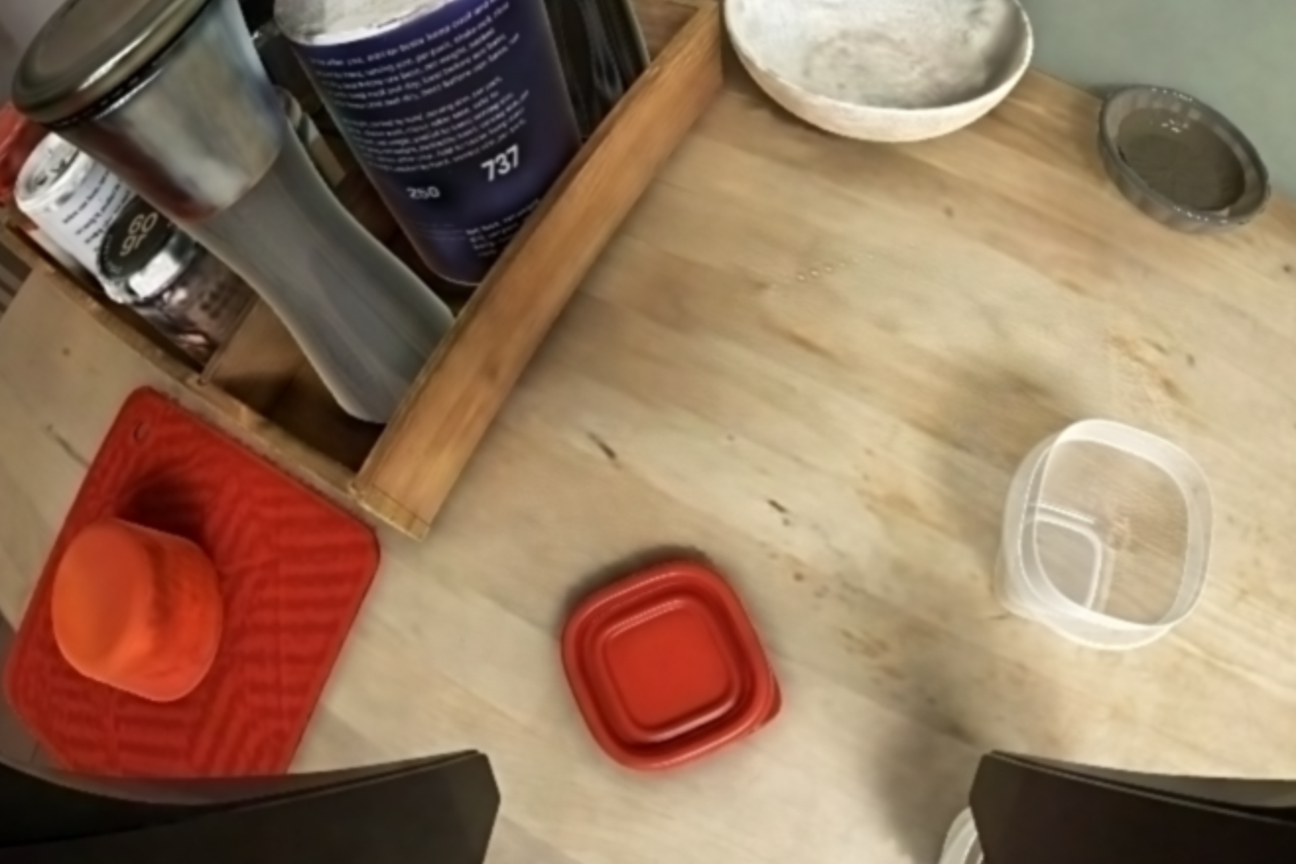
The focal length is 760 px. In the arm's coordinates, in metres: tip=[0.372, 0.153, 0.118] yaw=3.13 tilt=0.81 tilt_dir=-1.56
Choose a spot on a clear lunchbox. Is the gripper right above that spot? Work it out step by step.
Clear lunchbox: pixel (1125, 534)
Where the gripper would land: (742, 748)
Offset right in the image ≈ 0.144 m
Offset up in the image ≈ 0.071 m
Image right, in the arm's axes = (cos(yaw), sin(yaw)) = (cos(3.13), sin(3.13)) = (-1.000, 0.012)
Image up, in the arm's axes = (-sin(yaw), cos(yaw)) = (-0.012, -1.000)
Move = offset right · image right + offset up · image up = 0.144 · (-1.000, 0.012) + 0.071 · (-0.012, -1.000) = (-0.145, -0.069) m
Target = tip + move = (0.372, 0.153) + (-0.145, -0.069) = (0.227, 0.084) m
Distance to move = √((-0.145)² + (-0.069)²) = 0.161 m
Lined up (within 0.02 m)? 0.161 ≥ 0.02, so no
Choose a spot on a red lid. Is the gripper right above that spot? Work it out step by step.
Red lid: pixel (696, 642)
Where the gripper would land: (742, 748)
Offset right in the image ≈ -0.016 m
Offset up in the image ≈ 0.037 m
Image right, in the arm's axes = (cos(yaw), sin(yaw)) = (cos(3.13), sin(3.13)) = (-1.000, 0.012)
Image up, in the arm's axes = (-sin(yaw), cos(yaw)) = (-0.012, -1.000)
Move = offset right · image right + offset up · image up = -0.016 · (-1.000, 0.012) + 0.037 · (-0.012, -1.000) = (0.016, -0.037) m
Target = tip + move = (0.372, 0.153) + (0.016, -0.037) = (0.388, 0.116) m
Distance to move = √(0.016² + (-0.037)²) = 0.040 m
Lined up (within 0.02 m)? 0.040 ≥ 0.02, so no
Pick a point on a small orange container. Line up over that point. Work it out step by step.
Small orange container: pixel (134, 630)
Where the gripper would land: (742, 748)
Offset right in the image ≈ -0.221 m
Offset up in the image ≈ 0.020 m
Image right, in the arm's axes = (cos(yaw), sin(yaw)) = (cos(3.13), sin(3.13)) = (-1.000, 0.012)
Image up, in the arm's axes = (-sin(yaw), cos(yaw)) = (-0.012, -1.000)
Move = offset right · image right + offset up · image up = -0.221 · (-1.000, 0.012) + 0.020 · (-0.012, -1.000) = (0.221, -0.023) m
Target = tip + move = (0.372, 0.153) + (0.221, -0.023) = (0.593, 0.130) m
Distance to move = √(0.221² + (-0.023)²) = 0.222 m
Lined up to begin with (within 0.02 m)? 0.222 ≥ 0.02, so no
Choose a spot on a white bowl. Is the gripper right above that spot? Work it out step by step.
White bowl: pixel (847, 42)
Where the gripper would land: (742, 748)
Offset right in the image ≈ 0.055 m
Offset up in the image ≈ 0.334 m
Image right, in the arm's axes = (cos(yaw), sin(yaw)) = (cos(3.13), sin(3.13)) = (-1.000, 0.012)
Image up, in the arm's axes = (-sin(yaw), cos(yaw)) = (-0.012, -1.000)
Move = offset right · image right + offset up · image up = 0.055 · (-1.000, 0.012) + 0.334 · (-0.012, -1.000) = (-0.059, -0.333) m
Target = tip + move = (0.372, 0.153) + (-0.059, -0.333) = (0.313, -0.180) m
Distance to move = √((-0.059)² + (-0.333)²) = 0.338 m
Lined up (within 0.02 m)? 0.338 ≥ 0.02, so no
